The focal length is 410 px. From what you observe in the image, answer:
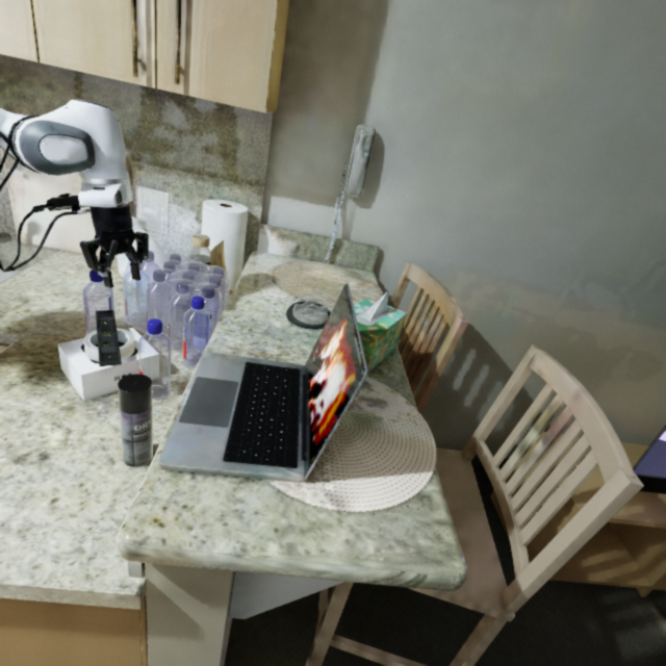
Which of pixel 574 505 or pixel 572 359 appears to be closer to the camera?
pixel 574 505

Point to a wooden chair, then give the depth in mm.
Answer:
(455, 478), 1139 mm

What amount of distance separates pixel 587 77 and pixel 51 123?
1.498 meters

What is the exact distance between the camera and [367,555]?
55.7cm

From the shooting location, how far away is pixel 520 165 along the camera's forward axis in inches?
56.39

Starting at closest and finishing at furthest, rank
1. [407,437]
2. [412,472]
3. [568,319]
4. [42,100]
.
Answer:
[412,472] < [407,437] < [42,100] < [568,319]

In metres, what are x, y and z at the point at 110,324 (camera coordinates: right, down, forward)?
(-0.503, -0.020, 0.929)

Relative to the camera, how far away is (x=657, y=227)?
1.549 m

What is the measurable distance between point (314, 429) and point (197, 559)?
0.242 metres

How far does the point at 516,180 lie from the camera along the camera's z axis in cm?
145.5

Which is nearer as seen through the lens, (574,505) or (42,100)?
(42,100)

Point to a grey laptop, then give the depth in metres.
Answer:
(290,419), 0.738 metres

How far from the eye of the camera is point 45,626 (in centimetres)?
65.1

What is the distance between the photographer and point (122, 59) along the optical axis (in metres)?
0.997

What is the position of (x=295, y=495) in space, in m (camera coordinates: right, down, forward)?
(-0.057, 0.243, 0.612)

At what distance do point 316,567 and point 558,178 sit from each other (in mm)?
1498

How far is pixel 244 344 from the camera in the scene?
3.121 feet

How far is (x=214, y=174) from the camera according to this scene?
1.392m

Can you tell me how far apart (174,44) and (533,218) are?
4.176 ft
